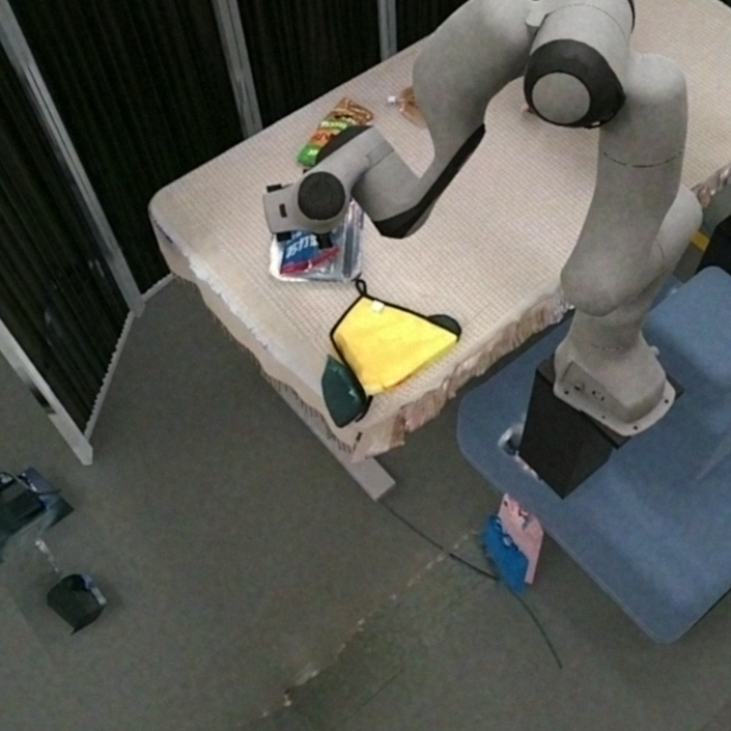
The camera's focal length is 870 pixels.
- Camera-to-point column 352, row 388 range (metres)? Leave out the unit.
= 1.55
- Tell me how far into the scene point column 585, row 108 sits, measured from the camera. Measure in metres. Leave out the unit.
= 0.99
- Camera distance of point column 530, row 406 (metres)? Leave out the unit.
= 1.70
